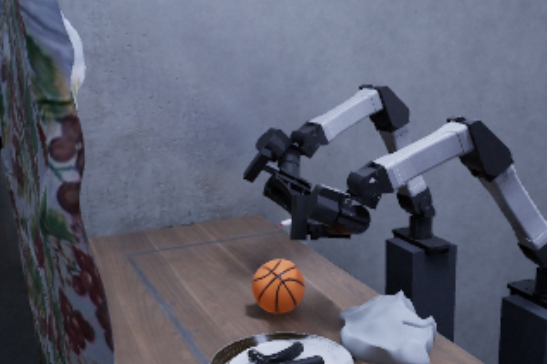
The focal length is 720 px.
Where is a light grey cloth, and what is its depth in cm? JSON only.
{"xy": [399, 325], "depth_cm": 134.2}
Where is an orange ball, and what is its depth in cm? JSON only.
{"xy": [285, 283], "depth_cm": 152.1}
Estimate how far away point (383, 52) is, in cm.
238.0
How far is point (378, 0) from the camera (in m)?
2.330
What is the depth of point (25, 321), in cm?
223.5
